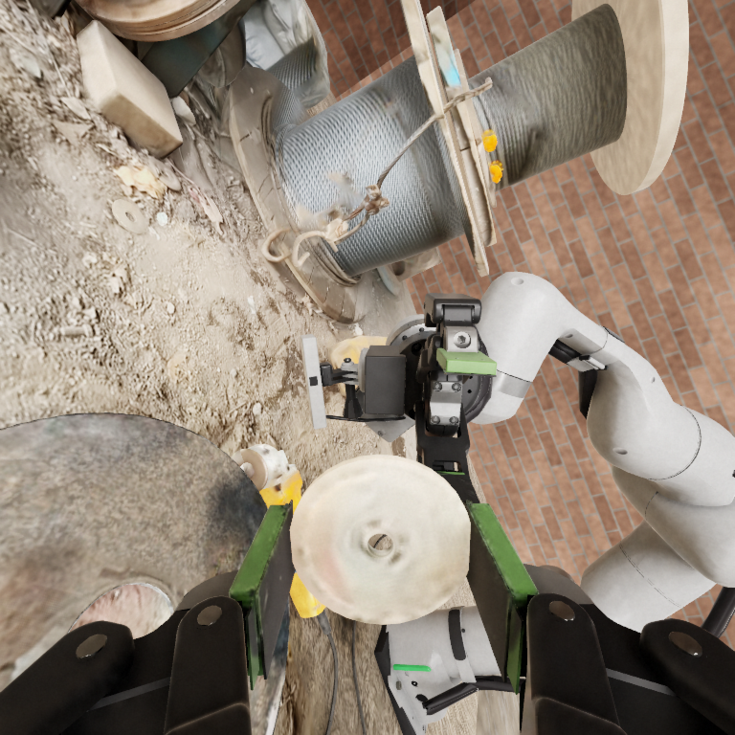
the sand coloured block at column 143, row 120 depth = 21 inches.
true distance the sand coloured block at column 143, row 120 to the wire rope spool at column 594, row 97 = 35 inches.
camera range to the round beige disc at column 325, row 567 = 4 inches.
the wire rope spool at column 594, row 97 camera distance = 30 inches.
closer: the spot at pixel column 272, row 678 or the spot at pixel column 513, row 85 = The spot at pixel column 272, row 678.
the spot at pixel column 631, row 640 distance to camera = 3 inches.
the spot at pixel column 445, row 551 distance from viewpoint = 4 inches.
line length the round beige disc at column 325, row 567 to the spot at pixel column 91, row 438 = 11 inches.
